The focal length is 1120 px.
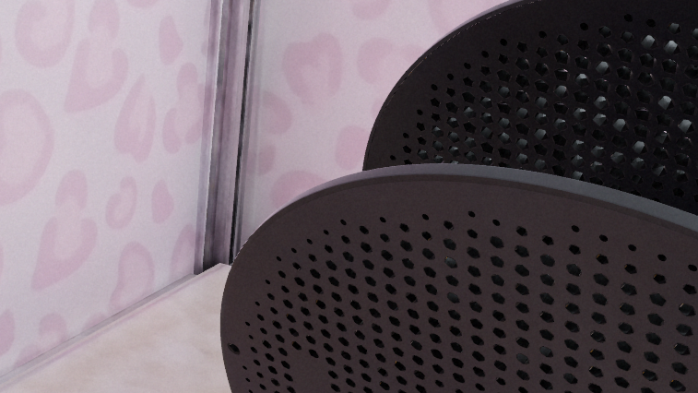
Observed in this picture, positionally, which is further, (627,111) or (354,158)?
(354,158)

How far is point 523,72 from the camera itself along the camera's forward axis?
252 millimetres

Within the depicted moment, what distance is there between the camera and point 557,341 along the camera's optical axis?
0.20 meters

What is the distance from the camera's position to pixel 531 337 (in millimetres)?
203

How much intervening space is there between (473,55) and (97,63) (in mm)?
525

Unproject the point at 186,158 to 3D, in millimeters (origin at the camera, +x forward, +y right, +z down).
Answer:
(876, -127, -30)

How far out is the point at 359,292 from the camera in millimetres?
225

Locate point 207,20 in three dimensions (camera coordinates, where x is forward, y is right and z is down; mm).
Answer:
(864, -110, -136)

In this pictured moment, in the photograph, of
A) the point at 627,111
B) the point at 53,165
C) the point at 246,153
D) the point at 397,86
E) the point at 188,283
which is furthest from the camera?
the point at 246,153

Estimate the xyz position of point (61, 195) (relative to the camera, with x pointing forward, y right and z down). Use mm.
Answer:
(732, -190, -1)

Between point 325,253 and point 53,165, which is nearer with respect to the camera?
point 325,253

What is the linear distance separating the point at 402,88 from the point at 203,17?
60.5 centimetres

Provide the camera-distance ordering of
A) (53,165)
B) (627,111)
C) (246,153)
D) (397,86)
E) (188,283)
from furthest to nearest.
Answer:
(246,153)
(188,283)
(53,165)
(397,86)
(627,111)

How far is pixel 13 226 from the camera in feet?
2.27

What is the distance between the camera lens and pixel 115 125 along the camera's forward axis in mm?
776

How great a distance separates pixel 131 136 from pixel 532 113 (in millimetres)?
574

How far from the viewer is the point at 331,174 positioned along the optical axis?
900mm

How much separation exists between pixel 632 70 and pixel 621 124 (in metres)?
0.02

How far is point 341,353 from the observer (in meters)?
0.24

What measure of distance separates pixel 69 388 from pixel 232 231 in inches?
11.30

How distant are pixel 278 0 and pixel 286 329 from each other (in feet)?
2.17

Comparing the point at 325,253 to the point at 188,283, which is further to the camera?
the point at 188,283

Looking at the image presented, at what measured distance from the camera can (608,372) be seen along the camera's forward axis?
198 millimetres
